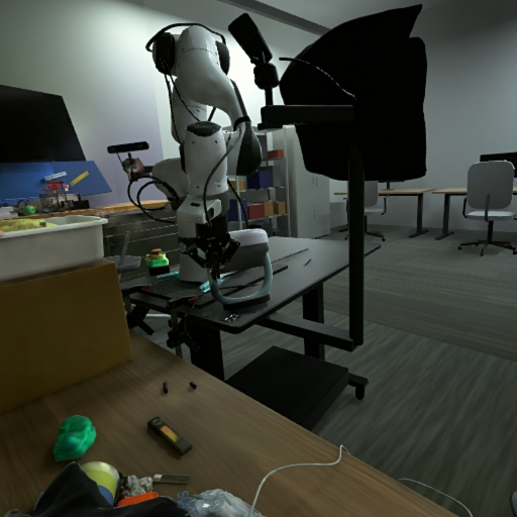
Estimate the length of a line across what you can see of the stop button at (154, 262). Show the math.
Real span ≈ 7.9 cm
Endpoints: (146, 264), (167, 260)
Span in the image = sqrt((167 - 146)^2 + (264 - 260)^2) = 21 px
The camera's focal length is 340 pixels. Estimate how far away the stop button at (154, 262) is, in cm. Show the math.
Depth = focal length * real span / span in the image = 340 * 7.9 / 21 = 127.9 cm
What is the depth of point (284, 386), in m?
1.548
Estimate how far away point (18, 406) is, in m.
0.711
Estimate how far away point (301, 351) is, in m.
2.226
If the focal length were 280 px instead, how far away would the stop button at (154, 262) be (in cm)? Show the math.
Depth = focal length * real span / span in the image = 280 * 7.9 / 21 = 105.3 cm
